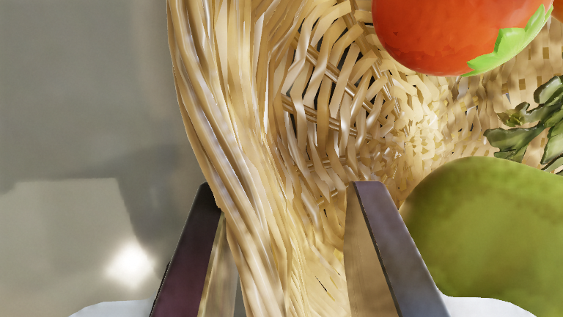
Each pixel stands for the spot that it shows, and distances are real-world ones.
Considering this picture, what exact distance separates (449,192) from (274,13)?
0.069 meters

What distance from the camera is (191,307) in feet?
0.136

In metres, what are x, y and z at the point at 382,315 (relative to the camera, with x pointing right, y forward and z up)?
(0.013, 0.046, -0.021)

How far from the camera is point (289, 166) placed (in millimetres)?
114

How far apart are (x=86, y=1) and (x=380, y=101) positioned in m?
0.091

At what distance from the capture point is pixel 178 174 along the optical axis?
0.106 metres

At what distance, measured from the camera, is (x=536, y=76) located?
138mm

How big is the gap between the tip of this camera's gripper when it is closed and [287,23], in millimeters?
52

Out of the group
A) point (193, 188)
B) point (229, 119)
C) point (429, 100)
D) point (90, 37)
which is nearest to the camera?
point (229, 119)

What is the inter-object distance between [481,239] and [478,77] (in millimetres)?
76

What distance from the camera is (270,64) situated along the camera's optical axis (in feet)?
0.328

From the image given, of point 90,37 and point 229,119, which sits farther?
point 90,37

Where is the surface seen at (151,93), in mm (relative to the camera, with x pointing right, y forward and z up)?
(-36, 97, 18)

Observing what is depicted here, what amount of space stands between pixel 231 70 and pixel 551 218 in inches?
3.18

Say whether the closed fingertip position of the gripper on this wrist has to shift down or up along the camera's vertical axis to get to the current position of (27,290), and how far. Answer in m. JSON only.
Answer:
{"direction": "down", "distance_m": 0.023}

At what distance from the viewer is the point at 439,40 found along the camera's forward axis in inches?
3.48

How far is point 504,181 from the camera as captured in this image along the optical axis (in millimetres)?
93

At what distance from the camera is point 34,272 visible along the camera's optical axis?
95 millimetres

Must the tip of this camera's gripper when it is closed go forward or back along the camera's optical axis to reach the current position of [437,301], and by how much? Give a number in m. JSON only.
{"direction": "back", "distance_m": 0.033}

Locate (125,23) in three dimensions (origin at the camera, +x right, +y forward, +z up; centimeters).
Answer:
(-4.0, 9.0, 3.5)

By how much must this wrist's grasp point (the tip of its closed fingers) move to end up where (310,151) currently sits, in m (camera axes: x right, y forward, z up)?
(0.008, 0.044, 0.015)

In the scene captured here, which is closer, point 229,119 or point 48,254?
point 229,119

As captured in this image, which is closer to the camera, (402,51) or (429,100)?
(402,51)

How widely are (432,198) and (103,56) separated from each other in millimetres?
99

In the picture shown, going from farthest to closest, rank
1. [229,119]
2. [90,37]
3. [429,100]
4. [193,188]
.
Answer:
[429,100] → [193,188] → [90,37] → [229,119]

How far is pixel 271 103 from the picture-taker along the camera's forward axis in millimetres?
104

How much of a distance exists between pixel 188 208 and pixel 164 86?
0.124 ft
